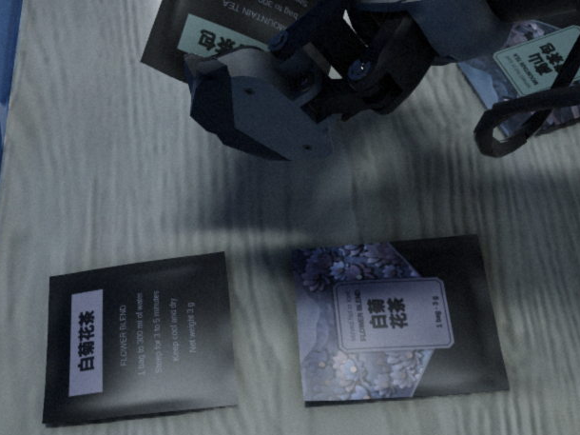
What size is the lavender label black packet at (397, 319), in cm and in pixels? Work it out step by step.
Physical size: about 8.9 cm
Endpoints: (297, 328), (493, 311)
Size in pixels = sqrt((493 - 297)^2 + (328 - 311)^2) = 197 px
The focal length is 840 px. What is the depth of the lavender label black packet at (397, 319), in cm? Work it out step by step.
Depth = focal length * physical size / size in pixels = 840 * 8.9 / 197 = 37.9 cm
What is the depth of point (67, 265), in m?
0.425
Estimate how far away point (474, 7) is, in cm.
27.3
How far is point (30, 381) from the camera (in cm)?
39.3
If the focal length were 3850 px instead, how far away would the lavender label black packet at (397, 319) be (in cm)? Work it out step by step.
Depth = focal length * physical size / size in pixels = 3850 * 8.9 / 197 = 173.9 cm
